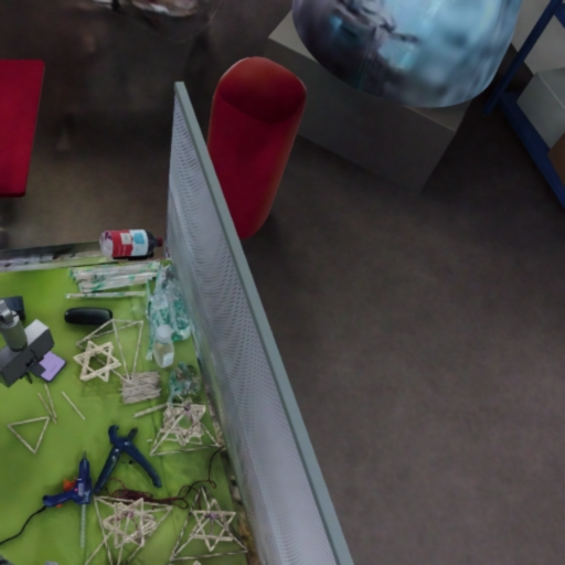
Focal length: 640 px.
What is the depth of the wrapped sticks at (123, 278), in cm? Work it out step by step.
Actual span ≈ 22.2 cm
Endpoints: (79, 284), (156, 274)
Span in pixels = √((156 - 79)² + (284 - 274)²) = 78 px
Depth = focal length × actual span / span in pixels = 640 × 22.2 / 78 = 182.2 cm
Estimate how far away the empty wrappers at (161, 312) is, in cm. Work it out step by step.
Actual span ≈ 11.6 cm
Endpoints: (147, 312), (186, 312)
Span in pixels = 186 - 147 = 39 px
Depth = focal length × actual span / span in pixels = 640 × 11.6 / 39 = 190.4 cm
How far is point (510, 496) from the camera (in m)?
2.627
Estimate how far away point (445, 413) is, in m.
2.759
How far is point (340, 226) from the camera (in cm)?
316.4
